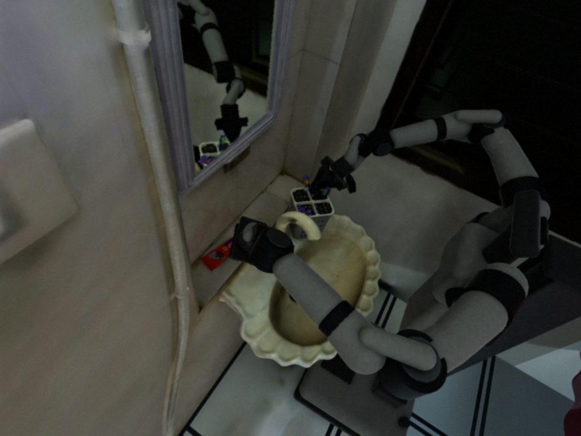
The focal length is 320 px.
Operator: I'd like to know the distance between the cream tap at <309, 228> and the mirror at <237, 50>. Measure in cm.
Robot: around 42.1 centimeters
Operator: I'd like to know the distance between pixel <288, 269> and pixel <224, 66>. Measure in cm.
Robot: around 37.7 centimeters
Operator: I'd like to know the distance between pixel <467, 402> and pixel <367, 125>. Measure in cm.
Robot: around 145.7 centimeters
Operator: I'd like to know the distance between pixel <18, 338> and pixel <394, 232>. Measure in cm.
Robot: around 150.0 centimeters
Operator: The mirror at <237, 50> nearer to the lens than the cream tap at <309, 228>?
Robot: yes
Operator: Give me the range from the camera to pixel <367, 125>. Measure in cm.
Robot: around 131.3 centimeters
Operator: is pixel <288, 269> closer than 71 centimeters to the camera
Robot: yes
Operator: From the camera, how far is pixel <538, 422> in cm?
Robot: around 160.9 centimeters
